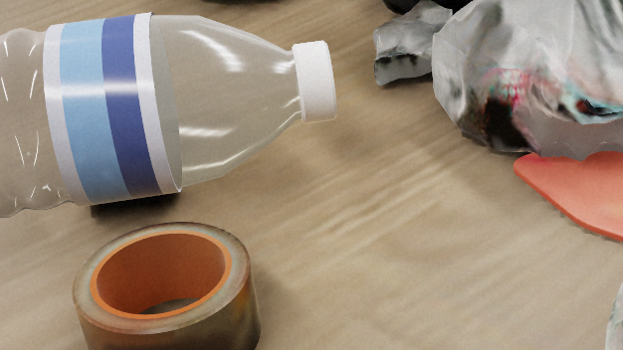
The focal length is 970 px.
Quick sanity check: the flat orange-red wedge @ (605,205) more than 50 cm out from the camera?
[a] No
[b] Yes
a
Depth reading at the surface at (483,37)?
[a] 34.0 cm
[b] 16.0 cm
a
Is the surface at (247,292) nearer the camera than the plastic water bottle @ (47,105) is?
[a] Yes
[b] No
a
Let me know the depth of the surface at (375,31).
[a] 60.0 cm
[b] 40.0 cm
b
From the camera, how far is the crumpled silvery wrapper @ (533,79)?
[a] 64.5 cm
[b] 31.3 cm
b
